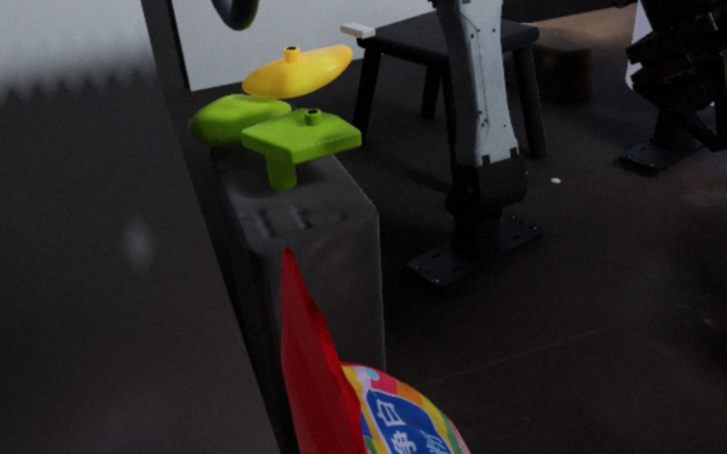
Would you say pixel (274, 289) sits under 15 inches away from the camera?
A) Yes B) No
B
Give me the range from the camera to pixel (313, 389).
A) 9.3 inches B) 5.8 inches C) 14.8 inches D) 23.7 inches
C
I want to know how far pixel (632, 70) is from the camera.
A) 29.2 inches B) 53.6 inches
B
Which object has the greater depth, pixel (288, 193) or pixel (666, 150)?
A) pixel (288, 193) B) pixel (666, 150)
B
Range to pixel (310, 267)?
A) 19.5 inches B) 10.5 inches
A
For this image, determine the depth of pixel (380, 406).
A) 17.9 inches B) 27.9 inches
A
